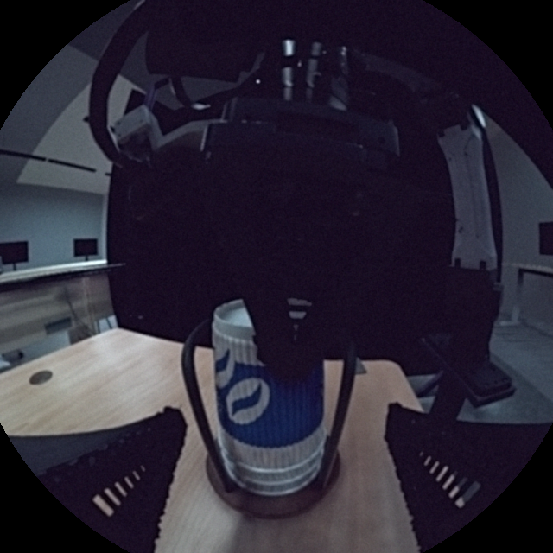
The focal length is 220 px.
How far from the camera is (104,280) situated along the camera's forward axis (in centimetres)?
124.8

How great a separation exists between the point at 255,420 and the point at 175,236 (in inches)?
62.99

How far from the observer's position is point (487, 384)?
0.15 meters

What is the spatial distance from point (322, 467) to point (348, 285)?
116 millimetres

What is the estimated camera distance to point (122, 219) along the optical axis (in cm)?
113.8

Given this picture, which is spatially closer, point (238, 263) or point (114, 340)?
point (238, 263)

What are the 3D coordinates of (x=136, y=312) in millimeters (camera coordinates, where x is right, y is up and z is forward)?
(-871, -224, 1140)

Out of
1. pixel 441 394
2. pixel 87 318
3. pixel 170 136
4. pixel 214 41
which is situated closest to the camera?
pixel 214 41

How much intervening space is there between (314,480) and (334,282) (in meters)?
0.15

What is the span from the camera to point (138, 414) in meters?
0.17

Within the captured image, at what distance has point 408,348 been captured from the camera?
1065mm

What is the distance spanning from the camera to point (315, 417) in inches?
3.86

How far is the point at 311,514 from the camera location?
8.0 cm

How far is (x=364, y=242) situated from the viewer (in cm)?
6.4

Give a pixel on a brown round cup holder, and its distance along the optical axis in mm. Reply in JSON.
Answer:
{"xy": [234, 497], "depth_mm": 88}

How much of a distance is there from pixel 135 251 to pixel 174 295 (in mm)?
476

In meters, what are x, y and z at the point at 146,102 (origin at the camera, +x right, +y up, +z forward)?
(-0.902, 1.208, 0.951)
